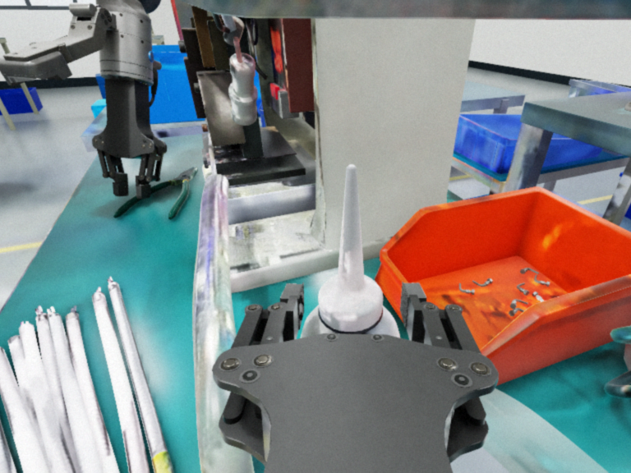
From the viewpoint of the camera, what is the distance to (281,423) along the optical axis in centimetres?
8.9

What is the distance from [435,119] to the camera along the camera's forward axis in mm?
312

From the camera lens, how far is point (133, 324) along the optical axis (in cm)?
30.8

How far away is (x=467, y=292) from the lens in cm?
30.4

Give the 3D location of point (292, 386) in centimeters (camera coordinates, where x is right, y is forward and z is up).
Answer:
(-0.6, 10.1, -4.4)

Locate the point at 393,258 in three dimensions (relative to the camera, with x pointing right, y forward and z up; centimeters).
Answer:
(7.2, 30.4, -2.0)

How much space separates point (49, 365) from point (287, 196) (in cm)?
24.7

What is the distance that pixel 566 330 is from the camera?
0.711ft

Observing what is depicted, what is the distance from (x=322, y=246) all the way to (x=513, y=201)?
190 millimetres

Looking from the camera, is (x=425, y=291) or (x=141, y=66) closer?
(x=425, y=291)

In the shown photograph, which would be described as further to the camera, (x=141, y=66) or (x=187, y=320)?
(x=141, y=66)

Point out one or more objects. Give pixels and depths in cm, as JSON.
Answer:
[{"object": "cutting pliers", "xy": [180, 180], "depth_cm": 55.1}, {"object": "white sleeved rod", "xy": [136, 369], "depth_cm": 25.9}]

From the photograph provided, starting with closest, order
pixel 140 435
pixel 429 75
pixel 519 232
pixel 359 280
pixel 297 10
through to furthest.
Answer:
pixel 297 10, pixel 359 280, pixel 140 435, pixel 429 75, pixel 519 232

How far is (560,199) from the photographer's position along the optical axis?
0.29 meters

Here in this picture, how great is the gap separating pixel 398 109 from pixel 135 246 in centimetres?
32.3

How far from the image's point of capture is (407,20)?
0.26 m

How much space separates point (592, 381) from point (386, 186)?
0.741 ft

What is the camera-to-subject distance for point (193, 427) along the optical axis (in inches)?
8.97
